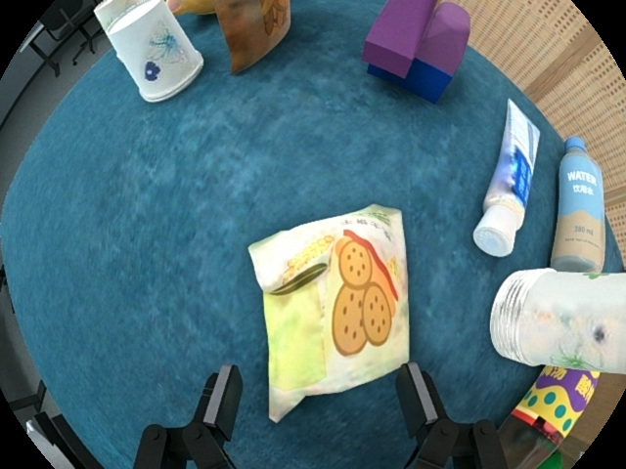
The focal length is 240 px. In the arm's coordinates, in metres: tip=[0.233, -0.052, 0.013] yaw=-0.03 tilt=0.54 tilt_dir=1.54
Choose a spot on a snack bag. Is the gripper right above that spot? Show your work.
Snack bag: pixel (330, 301)
Going straight down, the gripper lands at: (318, 355)
Gap right in the picture ≈ 0.004 m
Gap up in the picture ≈ 0.040 m
Picture right, in the arm's axes = (cos(yaw), sin(yaw)) = (cos(-0.03), sin(-0.03)) = (1.000, -0.030)
Picture up, in the arm's axes = (-sin(yaw), cos(yaw)) = (0.030, 1.000)
Move = gap right × picture right + gap up × picture up = 0.004 × (1.000, -0.030) + 0.040 × (0.030, 1.000) = (0.005, 0.040) m
Target = tip + move = (0.233, -0.052) + (0.005, 0.040) = (0.238, -0.012) m
Length of the move = √(0.005² + 0.040²) = 0.040 m
Lined up (within 0.02 m)? 0.040 ≥ 0.02, so no
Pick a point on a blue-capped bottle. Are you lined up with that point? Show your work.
Blue-capped bottle: pixel (582, 250)
Going straight down, the gripper lands at: (318, 355)
Gap right in the picture ≈ 0.217 m
Gap up in the picture ≈ 0.058 m
Picture right, in the arm's axes = (cos(yaw), sin(yaw)) = (cos(-0.03), sin(-0.03)) = (1.000, -0.030)
Picture up, in the arm's axes = (-sin(yaw), cos(yaw)) = (0.030, 1.000)
Move = gap right × picture right + gap up × picture up = 0.217 × (1.000, -0.030) + 0.058 × (0.030, 1.000) = (0.219, 0.051) m
Target = tip + move = (0.233, -0.052) + (0.219, 0.051) = (0.452, -0.001) m
Length of the move = √(0.219² + 0.051²) = 0.225 m
Lined up (within 0.02 m)? 0.225 ≥ 0.02, so no
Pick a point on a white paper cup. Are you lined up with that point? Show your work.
White paper cup: pixel (173, 60)
Going straight down, the gripper lands at: (318, 355)
Gap right in the picture ≈ -0.126 m
Gap up in the picture ≈ 0.227 m
Picture right, in the arm's axes = (cos(yaw), sin(yaw)) = (cos(-0.03), sin(-0.03)) = (1.000, -0.030)
Picture up, in the arm's axes = (-sin(yaw), cos(yaw)) = (0.030, 1.000)
Move = gap right × picture right + gap up × picture up = -0.126 × (1.000, -0.030) + 0.227 × (0.030, 1.000) = (-0.119, 0.231) m
Target = tip + move = (0.233, -0.052) + (-0.119, 0.231) = (0.114, 0.179) m
Length of the move = √((-0.119)² + 0.231²) = 0.260 m
Lined up (within 0.02 m)? 0.260 ≥ 0.02, so no
